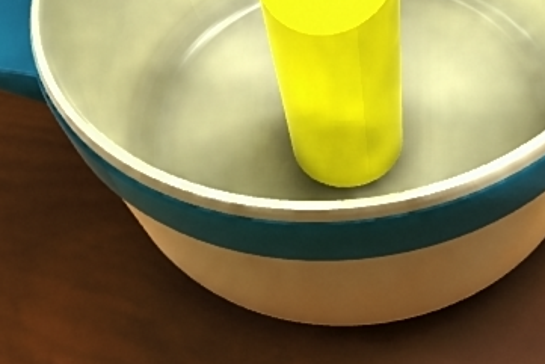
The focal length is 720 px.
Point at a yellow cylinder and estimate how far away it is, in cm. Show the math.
Pixel: (335, 85)
Opposite edges: (273, 57), (401, 54)
Span in pixels = sqrt((401 - 273)^2 + (57 - 54)^2) = 128 px
True span ≈ 2.7 cm
Depth = focal length * true span / span in pixels = 720 * 2.7 / 128 = 15.2 cm
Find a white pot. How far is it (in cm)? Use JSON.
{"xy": [97, 2], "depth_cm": 16.7}
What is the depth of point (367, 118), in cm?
15.4
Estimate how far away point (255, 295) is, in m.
0.143
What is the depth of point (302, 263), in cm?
12.4
